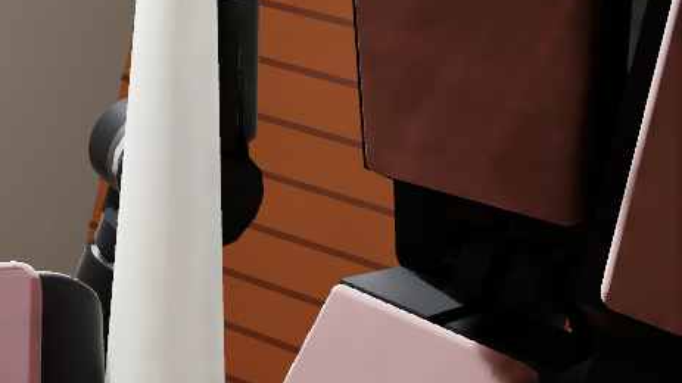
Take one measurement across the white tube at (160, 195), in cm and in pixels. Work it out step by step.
True size ≈ 1.3 cm
Edge pixels: (121, 195), (220, 195)
Apparent size = 220 - 121 = 99 px
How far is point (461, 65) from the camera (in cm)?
6.3
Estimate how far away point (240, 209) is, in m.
0.681
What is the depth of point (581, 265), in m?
0.070
